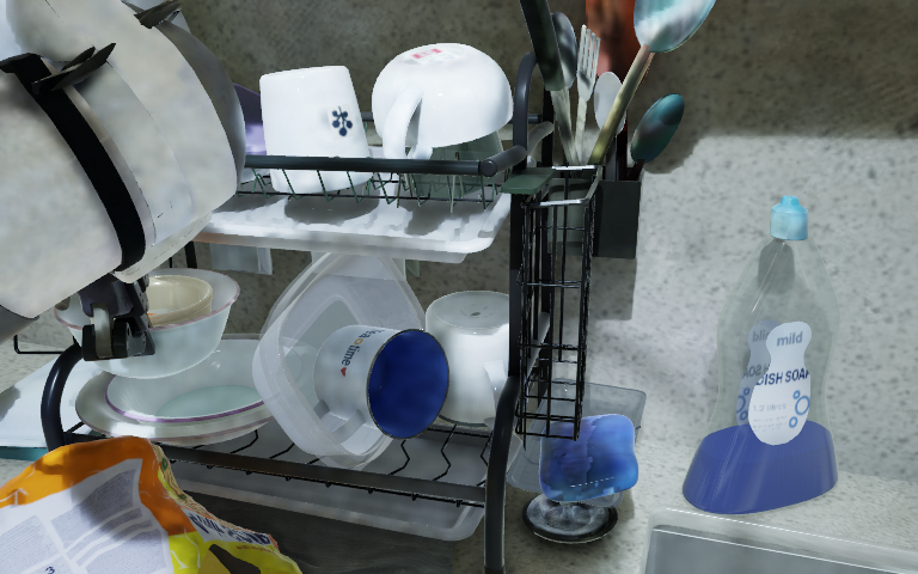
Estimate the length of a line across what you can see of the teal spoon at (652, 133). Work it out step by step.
Physical size ≈ 6.5 cm
Edges: (634, 161), (679, 94)
Apparent size = sqrt((679 - 634)^2 + (161 - 94)^2) = 81 px
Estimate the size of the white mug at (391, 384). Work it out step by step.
Physical size ≈ 12.2 cm
Edges: (313, 384), (449, 384)
Apparent size = 449 - 313 = 136 px
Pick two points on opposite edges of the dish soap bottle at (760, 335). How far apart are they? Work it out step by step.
Physical size ≈ 24.4 cm
Edges: (759, 512), (762, 238)
Apparent size = sqrt((762 - 759)^2 + (512 - 238)^2) = 274 px
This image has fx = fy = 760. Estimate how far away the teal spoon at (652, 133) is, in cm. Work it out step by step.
Distance from the camera = focal length * physical size / apparent size = 760 * 6.5 / 81 = 61.0 cm
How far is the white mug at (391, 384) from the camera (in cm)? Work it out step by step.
Distance from the camera = focal length * physical size / apparent size = 760 * 12.2 / 136 = 68.2 cm
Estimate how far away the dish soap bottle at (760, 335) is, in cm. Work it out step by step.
Distance from the camera = focal length * physical size / apparent size = 760 * 24.4 / 274 = 67.7 cm
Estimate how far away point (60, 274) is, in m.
0.309
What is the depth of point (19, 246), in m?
0.289
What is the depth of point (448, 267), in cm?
82.4
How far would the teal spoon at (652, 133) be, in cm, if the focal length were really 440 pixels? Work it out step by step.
Distance from the camera = focal length * physical size / apparent size = 440 * 6.5 / 81 = 35.3 cm
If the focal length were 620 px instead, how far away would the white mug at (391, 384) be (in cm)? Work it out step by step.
Distance from the camera = focal length * physical size / apparent size = 620 * 12.2 / 136 = 55.6 cm
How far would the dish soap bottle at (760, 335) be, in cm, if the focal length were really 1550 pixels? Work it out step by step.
Distance from the camera = focal length * physical size / apparent size = 1550 * 24.4 / 274 = 138.0 cm
